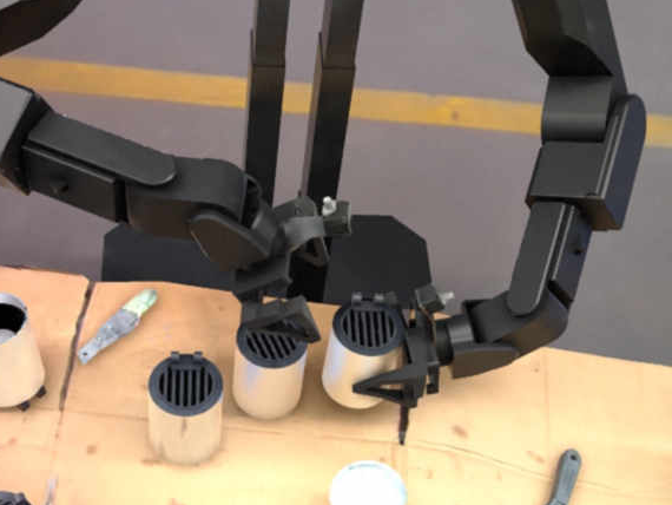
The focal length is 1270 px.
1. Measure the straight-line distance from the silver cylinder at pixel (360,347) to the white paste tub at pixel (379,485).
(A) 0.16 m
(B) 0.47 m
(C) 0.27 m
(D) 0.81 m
(A)
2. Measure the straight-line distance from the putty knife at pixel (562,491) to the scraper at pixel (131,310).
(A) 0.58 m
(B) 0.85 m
(A)
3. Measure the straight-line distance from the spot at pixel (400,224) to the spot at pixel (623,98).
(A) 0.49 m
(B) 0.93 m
(B)
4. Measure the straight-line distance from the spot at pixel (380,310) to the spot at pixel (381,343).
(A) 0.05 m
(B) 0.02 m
(A)
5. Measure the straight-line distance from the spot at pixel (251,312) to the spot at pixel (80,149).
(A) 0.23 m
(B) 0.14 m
(A)
